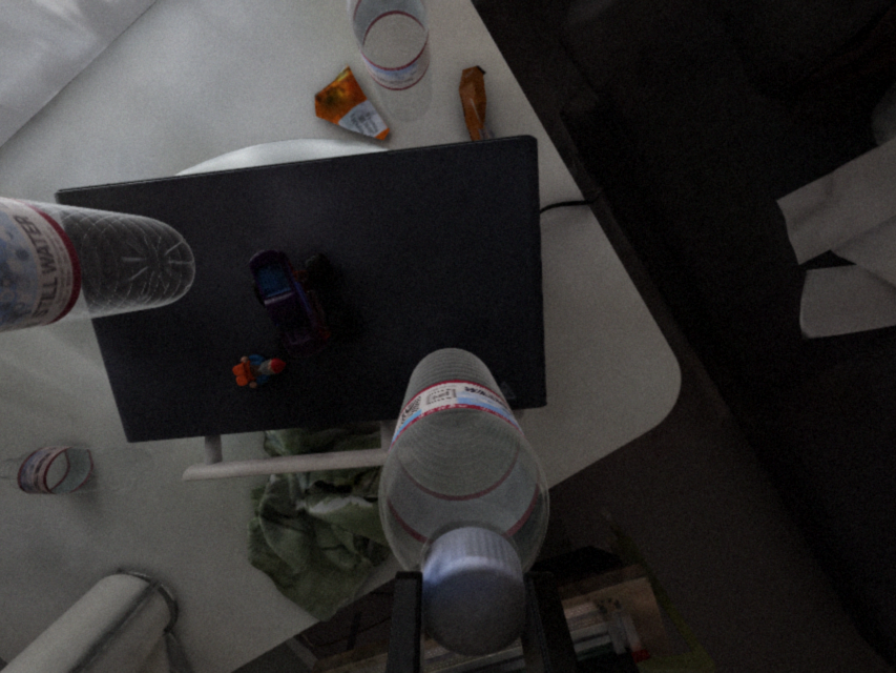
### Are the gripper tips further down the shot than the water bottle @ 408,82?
yep

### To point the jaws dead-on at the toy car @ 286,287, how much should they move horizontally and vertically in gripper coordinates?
left by 4.1 inches, up by 1.6 inches

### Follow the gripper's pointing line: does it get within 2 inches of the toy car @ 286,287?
nope

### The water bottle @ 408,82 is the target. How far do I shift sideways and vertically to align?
left by 1.4 inches, up by 7.5 inches

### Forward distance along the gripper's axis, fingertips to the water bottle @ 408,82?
13.2 inches

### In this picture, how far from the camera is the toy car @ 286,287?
8.7 inches

